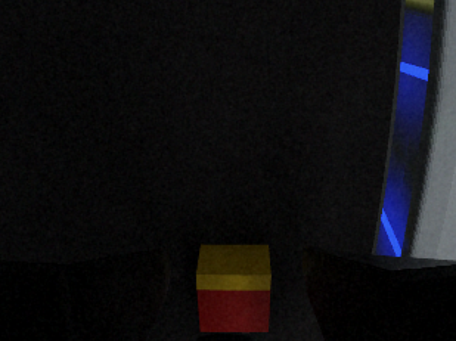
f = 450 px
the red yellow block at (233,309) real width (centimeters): 2.6
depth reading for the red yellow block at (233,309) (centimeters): 15.8
